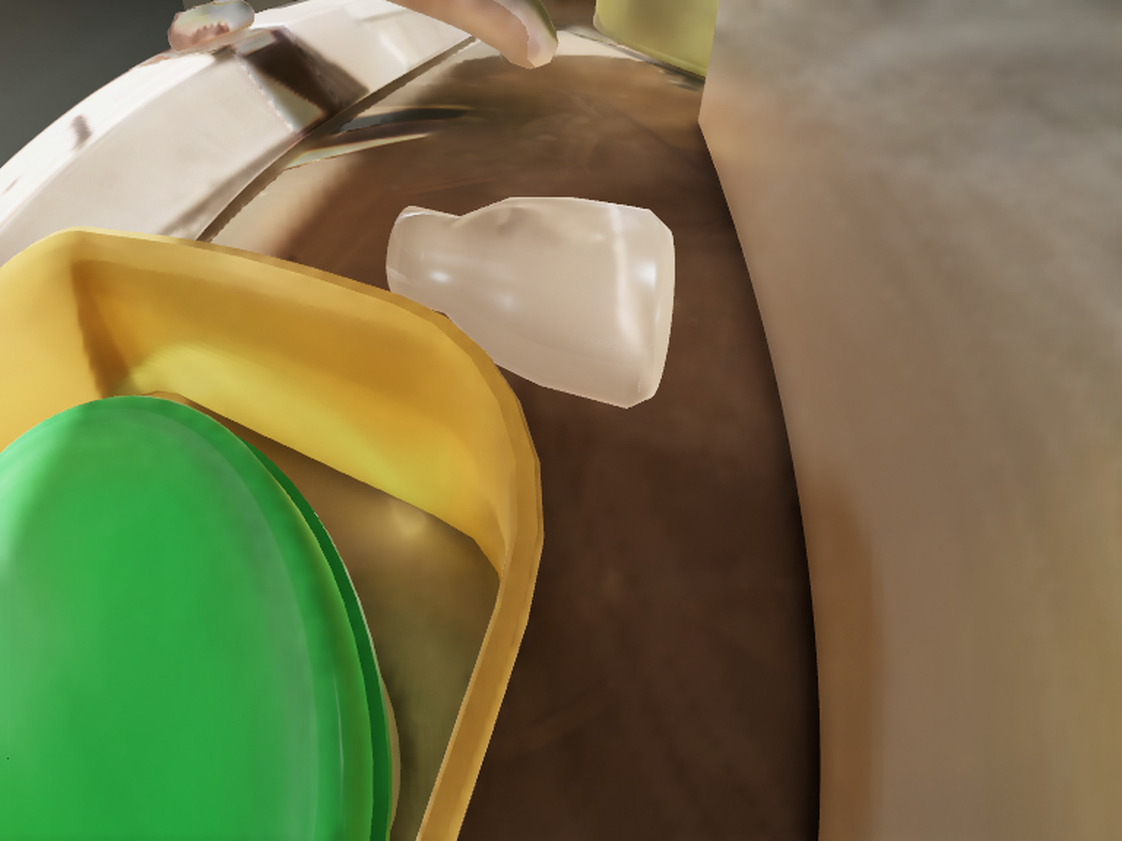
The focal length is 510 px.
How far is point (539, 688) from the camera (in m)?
0.101
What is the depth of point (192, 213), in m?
0.168
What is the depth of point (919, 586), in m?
0.070
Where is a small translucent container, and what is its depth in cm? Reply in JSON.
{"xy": [504, 282], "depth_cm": 11.3}
